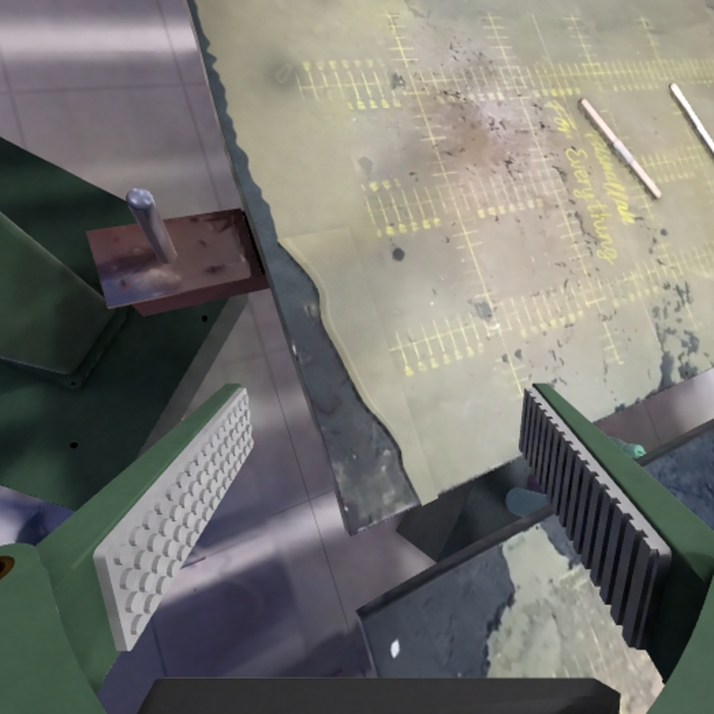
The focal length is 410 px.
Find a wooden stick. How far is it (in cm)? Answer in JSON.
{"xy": [612, 138], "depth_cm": 40.3}
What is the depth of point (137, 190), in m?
0.21
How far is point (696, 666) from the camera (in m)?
0.04
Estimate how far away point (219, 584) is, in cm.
102.4
